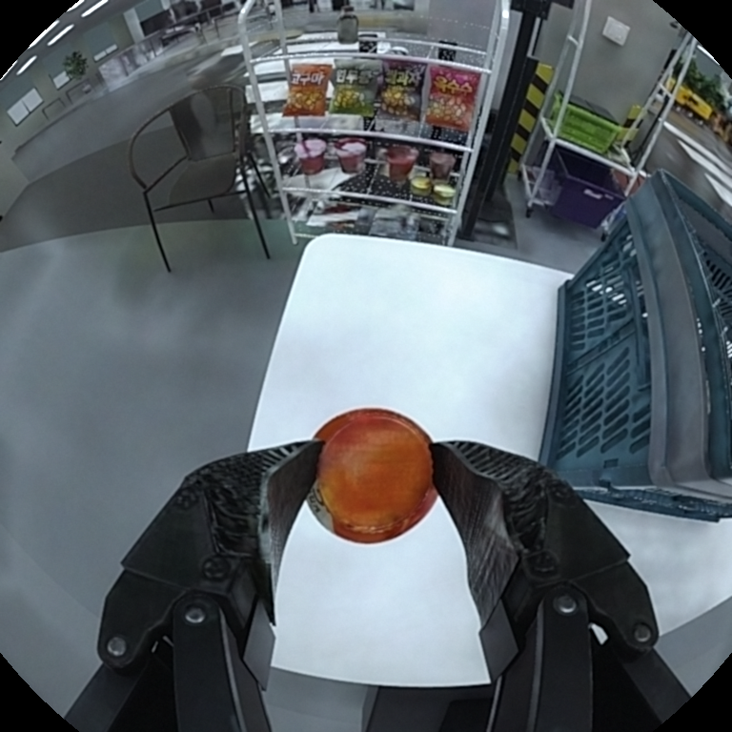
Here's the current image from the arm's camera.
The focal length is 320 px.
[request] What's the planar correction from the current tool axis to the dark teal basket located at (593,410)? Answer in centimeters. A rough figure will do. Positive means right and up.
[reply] 30, -8
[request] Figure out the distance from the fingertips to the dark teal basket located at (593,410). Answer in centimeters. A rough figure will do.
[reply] 38
